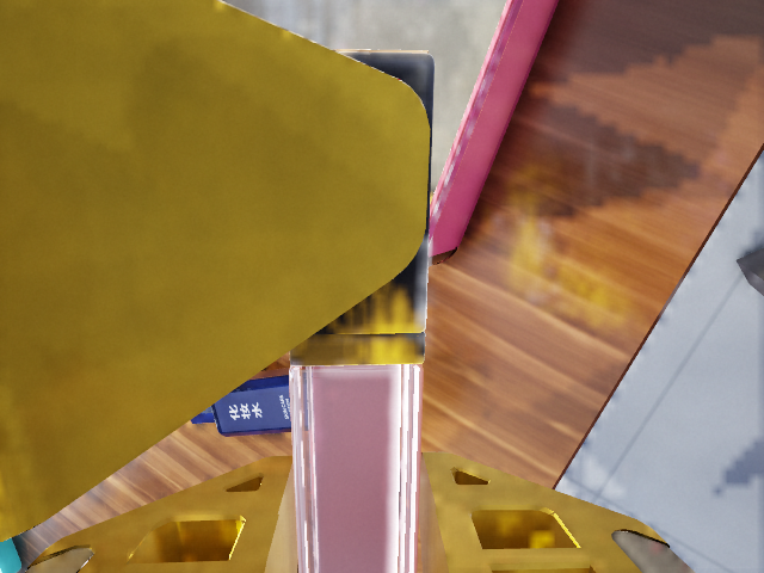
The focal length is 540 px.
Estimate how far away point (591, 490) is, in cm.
98.5
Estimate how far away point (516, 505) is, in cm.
7.0
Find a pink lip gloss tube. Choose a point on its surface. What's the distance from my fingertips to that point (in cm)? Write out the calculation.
Where the fingertips would meet: at (359, 471), depth ≈ 9.2 cm
Pink lip gloss tube: at (379, 414), depth ≈ 7.2 cm
Ahead = object depth - fingertip depth = 7.2 - 9.2 = -2.0 cm
Right of the fingertips ≈ 0.3 cm
Down from the fingertips ≈ -1.4 cm
Distance = sqrt(ahead^2 + right^2 + down^2) = sqrt((-2.0)^2 + 0.3^2 + (-1.4)^2) = 2.5 cm
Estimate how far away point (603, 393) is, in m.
0.214
